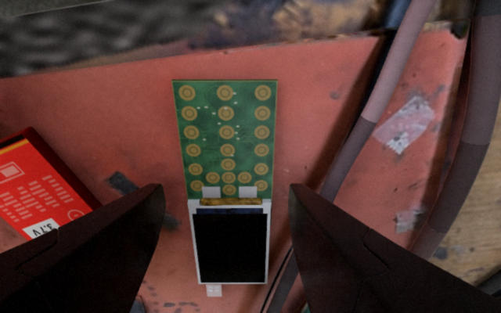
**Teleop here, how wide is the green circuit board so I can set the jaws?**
around 3.3 cm

